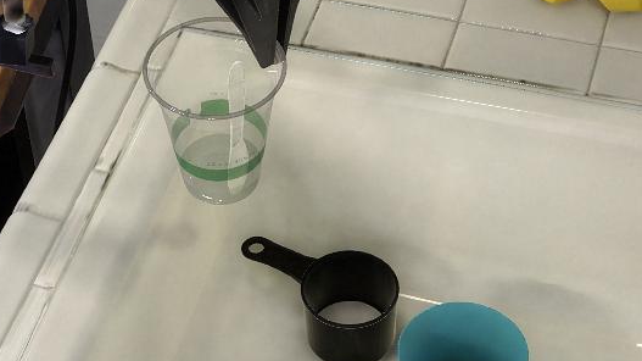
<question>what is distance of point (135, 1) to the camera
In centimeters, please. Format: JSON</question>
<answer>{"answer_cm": 137}</answer>
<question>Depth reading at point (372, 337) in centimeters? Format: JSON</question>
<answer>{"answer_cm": 135}</answer>
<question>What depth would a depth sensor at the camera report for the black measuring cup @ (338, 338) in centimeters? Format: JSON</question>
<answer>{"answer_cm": 134}</answer>
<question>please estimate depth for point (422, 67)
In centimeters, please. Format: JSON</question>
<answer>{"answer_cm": 132}</answer>
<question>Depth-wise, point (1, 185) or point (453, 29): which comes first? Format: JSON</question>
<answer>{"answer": "point (453, 29)"}</answer>
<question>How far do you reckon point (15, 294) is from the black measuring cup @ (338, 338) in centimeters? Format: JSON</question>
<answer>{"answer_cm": 28}</answer>
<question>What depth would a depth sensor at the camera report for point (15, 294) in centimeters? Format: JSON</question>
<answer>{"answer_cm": 117}</answer>
